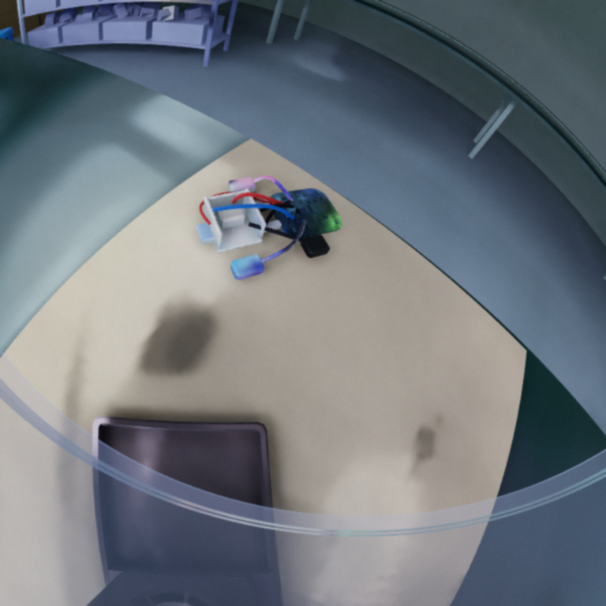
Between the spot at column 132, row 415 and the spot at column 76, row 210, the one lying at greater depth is the spot at column 76, row 210.
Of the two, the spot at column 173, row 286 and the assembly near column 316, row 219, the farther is the assembly near column 316, row 219.
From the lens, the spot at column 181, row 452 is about 0.109 metres away.
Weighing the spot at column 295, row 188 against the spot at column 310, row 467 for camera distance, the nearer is the spot at column 310, row 467.
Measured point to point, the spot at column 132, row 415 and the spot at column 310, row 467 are 0.080 metres apart.
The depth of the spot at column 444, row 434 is 0.146 metres.
